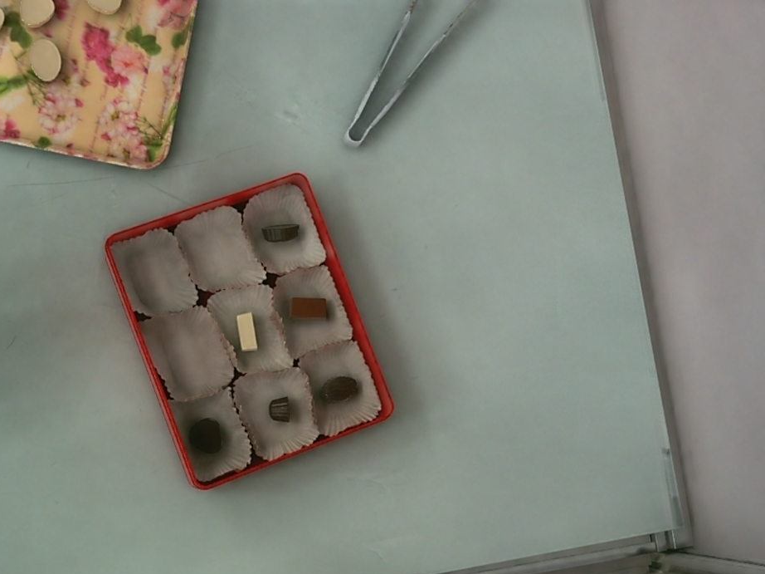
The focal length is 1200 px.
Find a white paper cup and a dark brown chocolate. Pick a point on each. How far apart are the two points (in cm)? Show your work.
White paper cup: pixel (255, 213), depth ≈ 117.0 cm
Dark brown chocolate: pixel (333, 388), depth ≈ 114.8 cm
Difference across the image ≈ 18.5 cm
Depth difference = 117.0 - 114.8 = 2.2 cm
Distance = sqrt(difference across the image^2 + depth difference^2) = sqrt(18.5^2 + 2.2^2) = 18.6 cm
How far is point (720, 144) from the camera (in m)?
1.095
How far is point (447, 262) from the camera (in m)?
1.208
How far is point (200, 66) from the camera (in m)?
1.184
